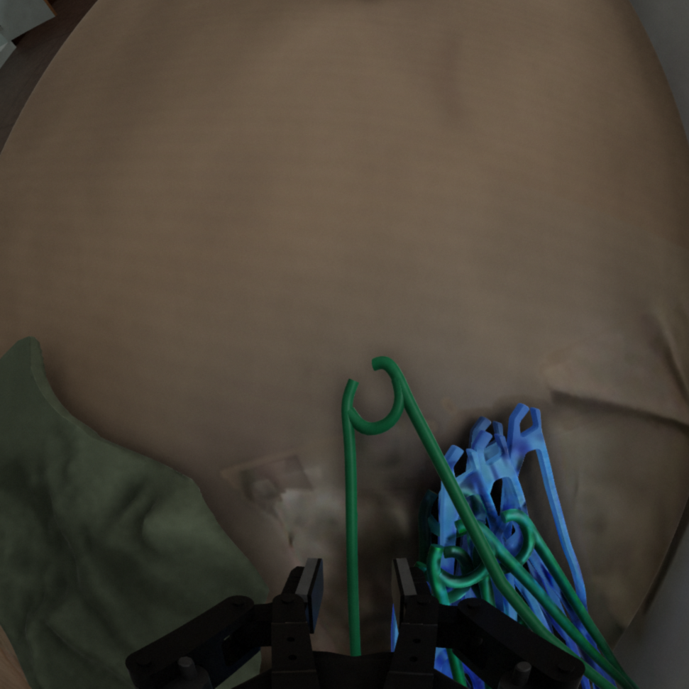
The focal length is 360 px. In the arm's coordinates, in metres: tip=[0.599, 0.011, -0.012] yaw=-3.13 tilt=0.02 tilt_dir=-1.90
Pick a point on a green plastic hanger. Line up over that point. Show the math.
Green plastic hanger: at (400, 394)
Going straight down, the gripper lands at: (358, 521)
Error right in the image ~ 0.024 m
Error up in the image ~ 0.091 m
Image right, in the arm's axes = (cos(yaw), sin(yaw)) = (cos(-3.13), sin(-3.13)) = (-1.000, -0.012)
Image up, in the arm's axes = (-sin(yaw), cos(yaw)) = (0.012, -1.000)
Move = error right * image right + error up * image up = 0.024 * (-1.000, -0.012) + 0.091 * (0.012, -1.000) = (-0.023, -0.091) m
Target = tip + move = (0.599, 0.011) + (-0.023, -0.091) = (0.576, -0.080) m
Distance to move = sqrt((-0.023)**2 + (-0.091)**2) = 0.094 m
Lined up before the move (within 0.02 m)? 0.094 >= 0.02, so no
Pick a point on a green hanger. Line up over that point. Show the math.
Green hanger: at (531, 585)
Going straight down, the gripper lands at: (358, 521)
Error right in the image ~ 0.108 m
Error up in the image ~ -0.036 m
Image right, in the arm's axes = (cos(yaw), sin(yaw)) = (cos(-3.13), sin(-3.13)) = (-1.000, -0.012)
Image up, in the arm's axes = (-sin(yaw), cos(yaw)) = (0.012, -1.000)
Move = error right * image right + error up * image up = 0.108 * (-1.000, -0.012) + (-0.036) * (0.012, -1.000) = (-0.108, 0.035) m
Target = tip + move = (0.599, 0.011) + (-0.108, 0.035) = (0.491, 0.046) m
Distance to move = sqrt((-0.108)**2 + 0.035**2) = 0.114 m
Lined up before the move (within 0.02 m)? 0.114 >= 0.02, so no
